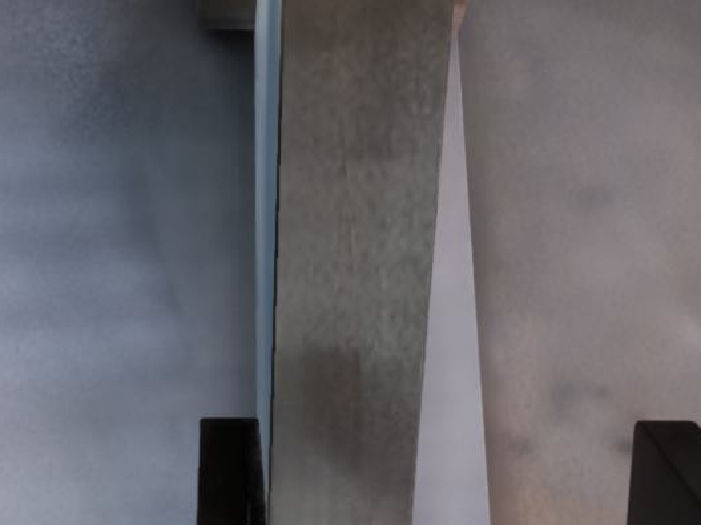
the point at [8, 235] distance from lens = 27 cm
the point at [20, 258] distance from lens = 27 cm
the point at [323, 132] distance from lens = 18 cm
the point at [0, 347] distance from lens = 26 cm
the point at [358, 60] distance from lens = 18 cm
